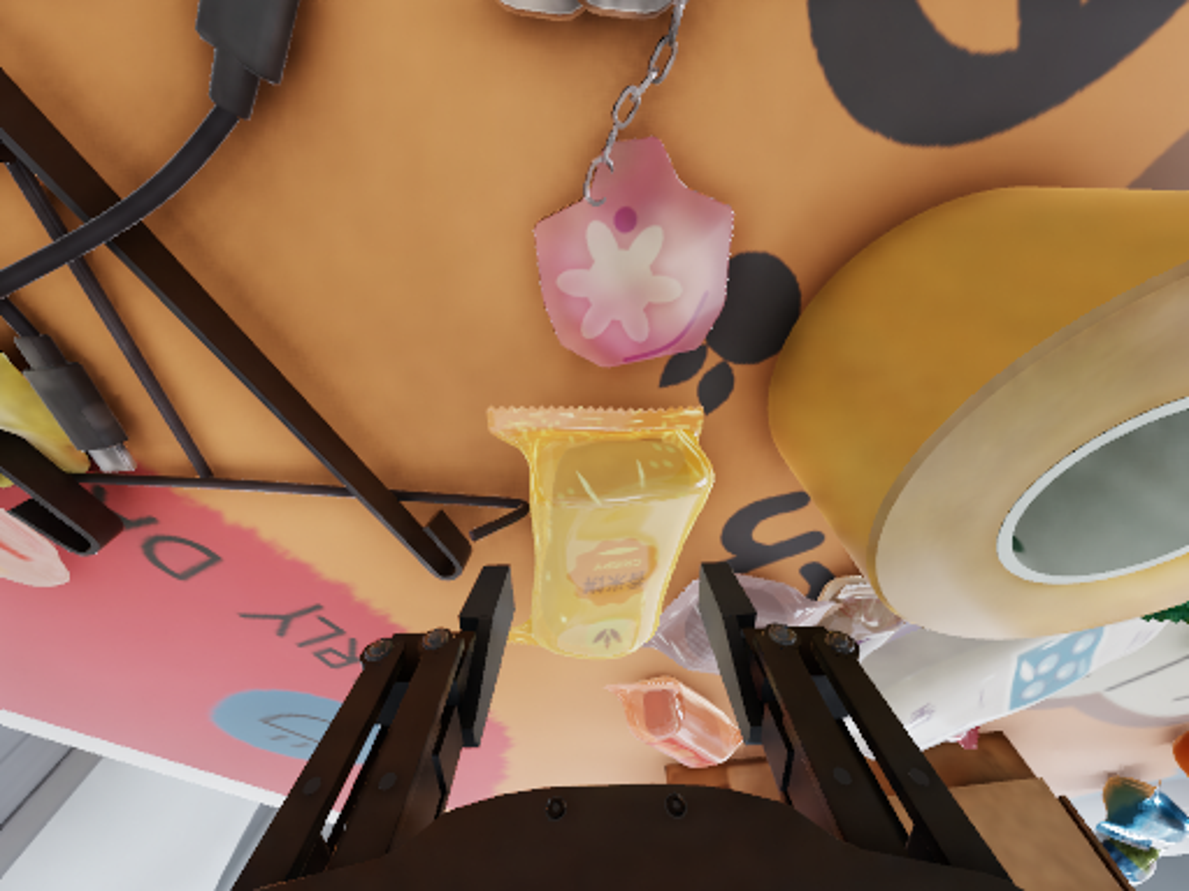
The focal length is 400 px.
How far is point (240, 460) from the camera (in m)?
0.112
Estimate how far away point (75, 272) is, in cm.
8.1
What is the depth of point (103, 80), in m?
0.067
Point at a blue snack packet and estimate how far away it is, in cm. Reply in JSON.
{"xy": [1125, 815], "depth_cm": 24.5}
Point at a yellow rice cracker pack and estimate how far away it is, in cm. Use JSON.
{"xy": [621, 555], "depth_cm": 10.1}
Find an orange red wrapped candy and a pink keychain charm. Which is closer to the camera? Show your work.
Orange red wrapped candy: at (672, 734), depth ≈ 16.2 cm
Pink keychain charm: at (669, 235), depth ≈ 7.8 cm
Depths: 7.8 < 16.2
Answer: pink keychain charm
